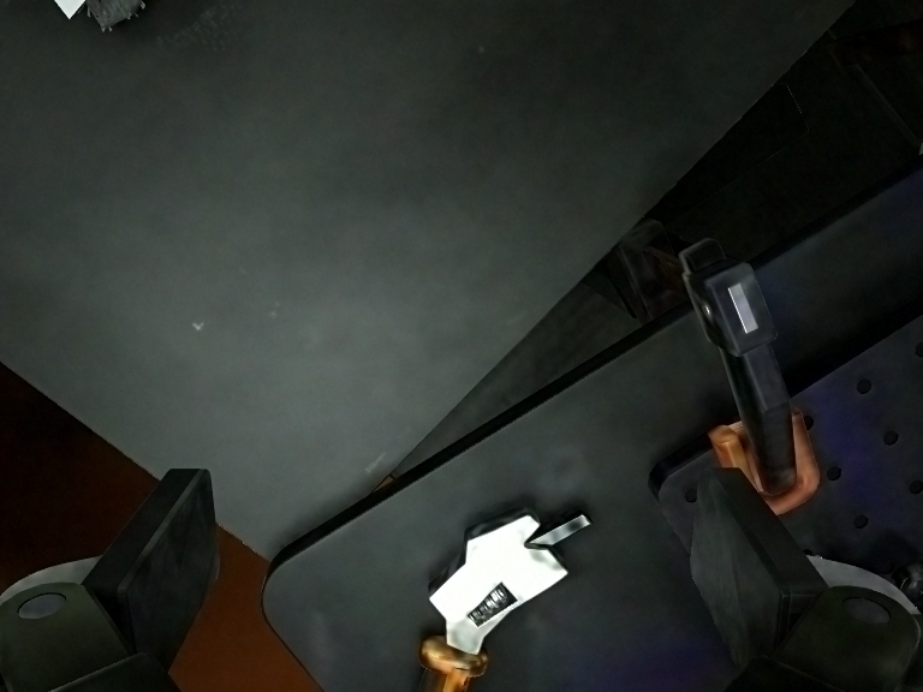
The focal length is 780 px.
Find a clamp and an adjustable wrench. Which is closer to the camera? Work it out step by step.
Clamp: pixel (764, 398), depth ≈ 25.8 cm
Adjustable wrench: pixel (524, 572), depth ≈ 30.3 cm
Compare the depths: 25.8 < 30.3
Answer: clamp
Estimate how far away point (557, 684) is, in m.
0.330
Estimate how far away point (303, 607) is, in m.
0.309
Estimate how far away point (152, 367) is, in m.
0.295
